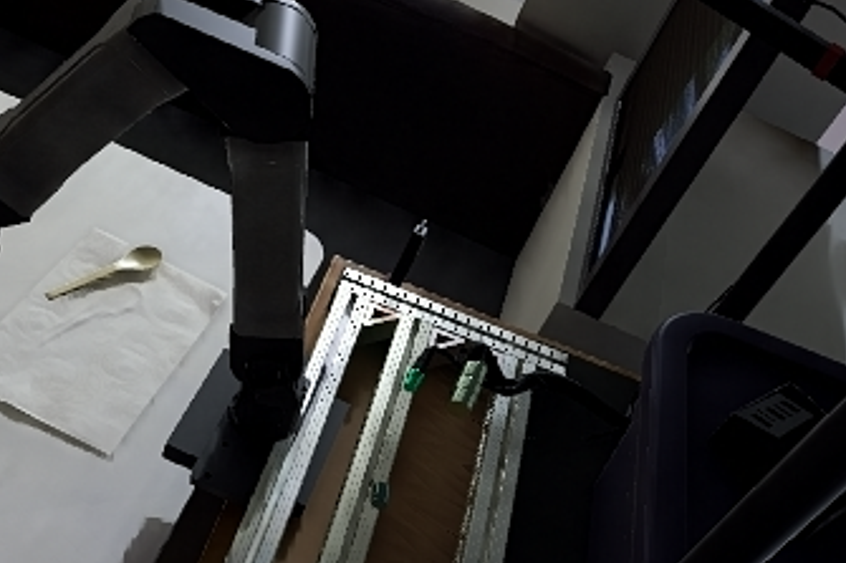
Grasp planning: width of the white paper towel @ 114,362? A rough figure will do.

18 cm.

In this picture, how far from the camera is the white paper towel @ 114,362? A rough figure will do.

107 cm.

